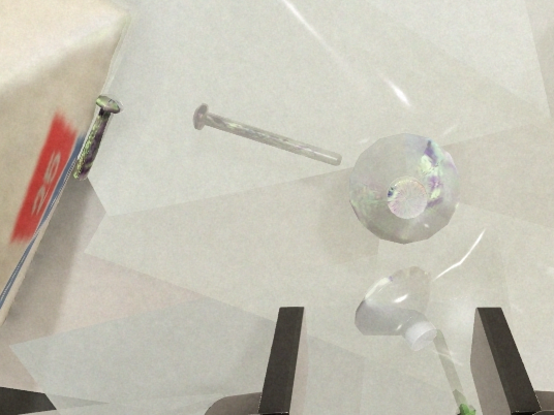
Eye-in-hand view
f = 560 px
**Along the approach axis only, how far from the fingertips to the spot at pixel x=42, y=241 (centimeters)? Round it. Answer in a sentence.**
In the gripper's forward direction, the gap from the tips to the spot at pixel x=42, y=241 measures 2 centimeters.

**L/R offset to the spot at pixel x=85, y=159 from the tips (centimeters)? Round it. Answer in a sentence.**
The left-right offset of the spot at pixel x=85, y=159 with respect to the end effector is 8 centimeters to the left.

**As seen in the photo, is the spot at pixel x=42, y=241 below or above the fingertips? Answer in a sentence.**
In the photo, the spot at pixel x=42, y=241 is above the fingertips.

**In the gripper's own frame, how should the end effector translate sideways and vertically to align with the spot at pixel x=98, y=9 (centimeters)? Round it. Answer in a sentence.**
In the gripper frame, pointing the fingers straight at the spot at pixel x=98, y=9 calls for a shift of 7 centimeters to the left and 8 centimeters up.

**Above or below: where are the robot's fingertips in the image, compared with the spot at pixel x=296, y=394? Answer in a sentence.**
The robot's fingertips appear above the spot at pixel x=296, y=394 in the image.

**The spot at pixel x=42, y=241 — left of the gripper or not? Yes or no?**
yes

